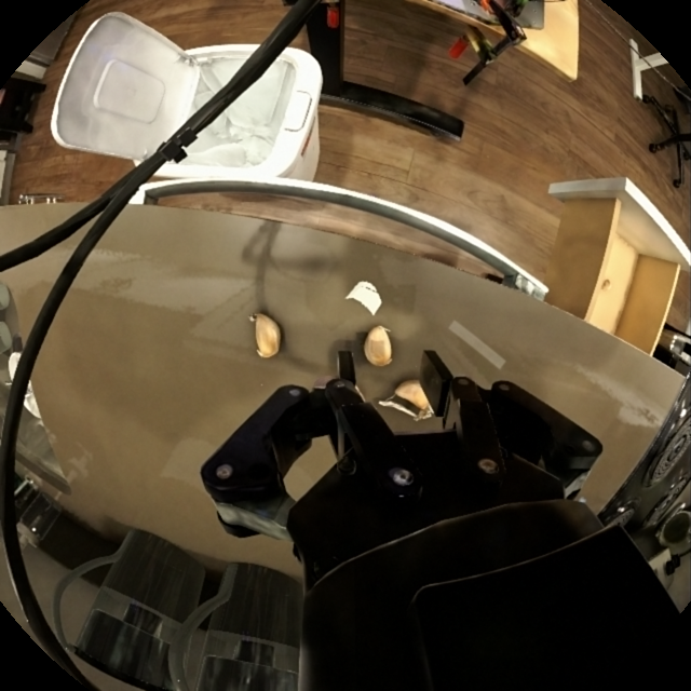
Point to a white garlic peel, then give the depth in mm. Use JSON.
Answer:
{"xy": [375, 302], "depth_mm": 208}

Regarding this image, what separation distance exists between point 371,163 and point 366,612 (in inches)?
45.63

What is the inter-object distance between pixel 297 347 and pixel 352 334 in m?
0.043

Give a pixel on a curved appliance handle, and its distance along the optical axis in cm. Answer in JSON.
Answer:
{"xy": [429, 225], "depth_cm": 28.5}

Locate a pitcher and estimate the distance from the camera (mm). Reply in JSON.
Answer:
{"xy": [159, 582], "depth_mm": 268}

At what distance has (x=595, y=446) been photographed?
76 millimetres

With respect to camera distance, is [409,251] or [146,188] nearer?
[146,188]

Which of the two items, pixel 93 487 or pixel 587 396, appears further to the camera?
pixel 93 487

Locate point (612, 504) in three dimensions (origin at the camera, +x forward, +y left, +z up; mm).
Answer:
(369, -553, -330)

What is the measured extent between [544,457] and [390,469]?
6.2cm

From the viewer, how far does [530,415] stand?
100 mm

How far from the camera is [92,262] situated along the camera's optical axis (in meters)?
0.189

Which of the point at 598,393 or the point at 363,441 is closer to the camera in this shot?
the point at 363,441

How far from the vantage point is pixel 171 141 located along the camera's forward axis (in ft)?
0.213

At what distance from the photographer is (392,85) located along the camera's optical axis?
2.679 ft

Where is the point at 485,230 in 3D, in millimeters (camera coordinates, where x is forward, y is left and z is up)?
(1038, -562, 462)

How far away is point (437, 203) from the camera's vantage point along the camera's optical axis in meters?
1.001

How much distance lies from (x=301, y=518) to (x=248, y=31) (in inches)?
60.23

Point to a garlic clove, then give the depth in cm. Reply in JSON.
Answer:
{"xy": [378, 347], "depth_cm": 20.8}

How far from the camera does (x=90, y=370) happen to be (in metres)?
0.228

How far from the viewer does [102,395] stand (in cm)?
23.9
